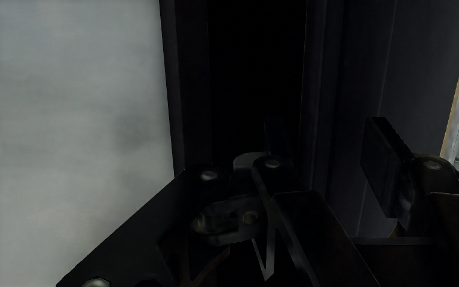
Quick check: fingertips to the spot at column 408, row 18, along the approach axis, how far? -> ~7.0 centimeters
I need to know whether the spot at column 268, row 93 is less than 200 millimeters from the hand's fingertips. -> no
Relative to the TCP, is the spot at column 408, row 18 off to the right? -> yes
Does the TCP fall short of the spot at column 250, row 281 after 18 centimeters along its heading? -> no
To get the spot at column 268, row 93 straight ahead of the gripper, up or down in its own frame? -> down
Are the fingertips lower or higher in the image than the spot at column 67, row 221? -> higher
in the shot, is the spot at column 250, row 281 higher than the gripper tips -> no
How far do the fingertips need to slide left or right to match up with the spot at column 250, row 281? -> left 2.4 centimeters
